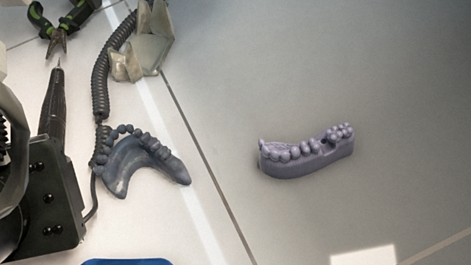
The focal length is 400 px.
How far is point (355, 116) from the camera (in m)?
0.31
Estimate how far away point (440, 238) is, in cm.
24.3
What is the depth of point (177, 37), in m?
0.40
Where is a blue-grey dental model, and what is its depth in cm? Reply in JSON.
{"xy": [155, 158], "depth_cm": 30.1}
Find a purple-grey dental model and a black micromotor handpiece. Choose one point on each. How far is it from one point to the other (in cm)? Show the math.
Purple-grey dental model: pixel (295, 157), depth ≈ 26.6 cm
Black micromotor handpiece: pixel (52, 117), depth ≈ 34.3 cm
Difference in the image plane ≈ 19.3 cm
Depth difference = 34.3 − 26.6 = 7.7 cm
Total distance = √(difference in the image plane² + depth difference²) = √(19.3² + 7.7²) = 20.8 cm
